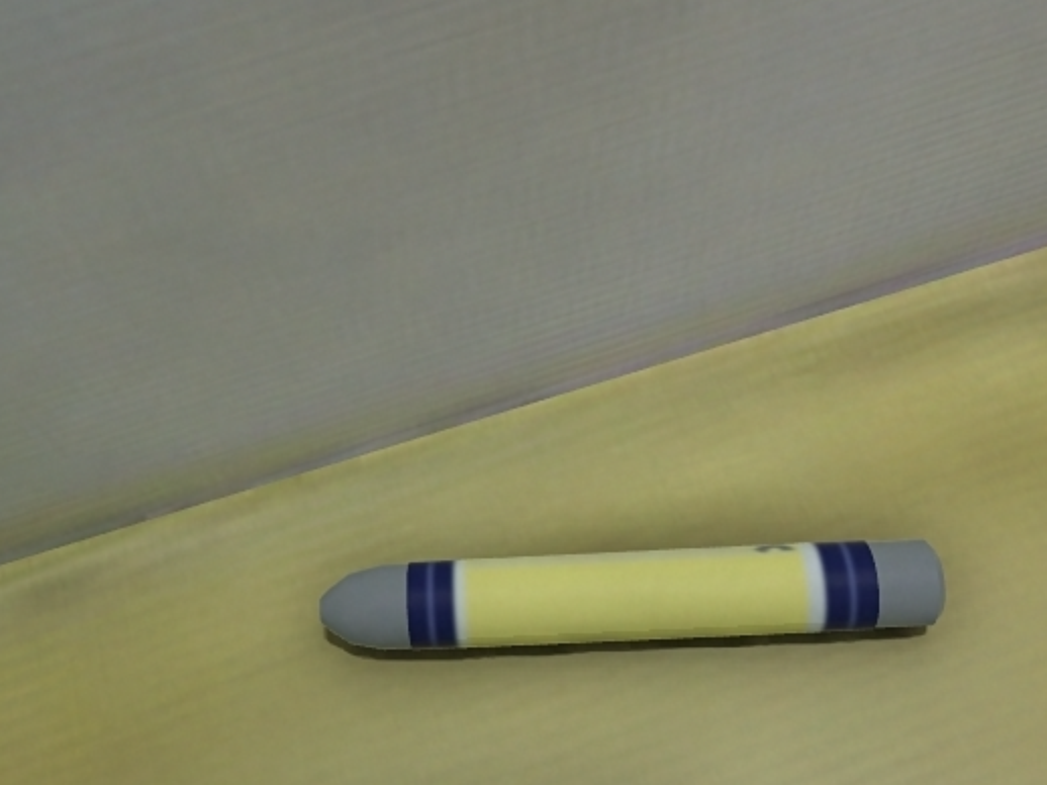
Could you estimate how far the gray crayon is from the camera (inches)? That's 5.7 inches.
